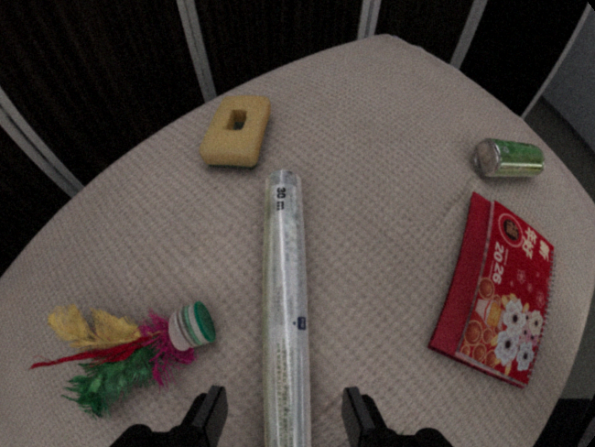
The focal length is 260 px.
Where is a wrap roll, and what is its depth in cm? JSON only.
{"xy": [283, 382], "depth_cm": 16.7}
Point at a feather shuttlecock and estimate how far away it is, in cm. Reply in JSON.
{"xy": [194, 329], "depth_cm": 18.6}
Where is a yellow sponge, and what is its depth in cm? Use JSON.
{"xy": [229, 140], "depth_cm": 27.9}
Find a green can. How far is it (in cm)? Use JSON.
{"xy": [488, 155], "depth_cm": 27.9}
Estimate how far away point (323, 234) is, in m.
0.262
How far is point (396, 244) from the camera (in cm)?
25.8
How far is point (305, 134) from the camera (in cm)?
32.8
